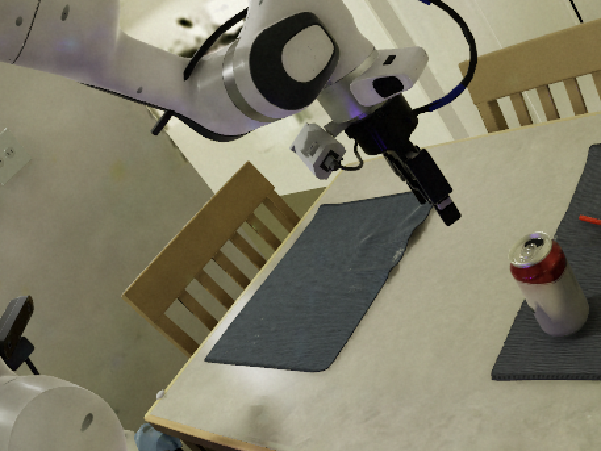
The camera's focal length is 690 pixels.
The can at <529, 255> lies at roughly 715 mm from the camera.
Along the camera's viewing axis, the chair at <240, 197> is 1519 mm out.
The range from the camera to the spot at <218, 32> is 723 mm.
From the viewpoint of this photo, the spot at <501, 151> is 1190 mm away.
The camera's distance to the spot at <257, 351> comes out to 1142 mm.
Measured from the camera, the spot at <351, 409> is 883 mm away.
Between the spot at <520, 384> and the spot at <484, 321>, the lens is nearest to the spot at <520, 384>.
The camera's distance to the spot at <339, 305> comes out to 1104 mm.
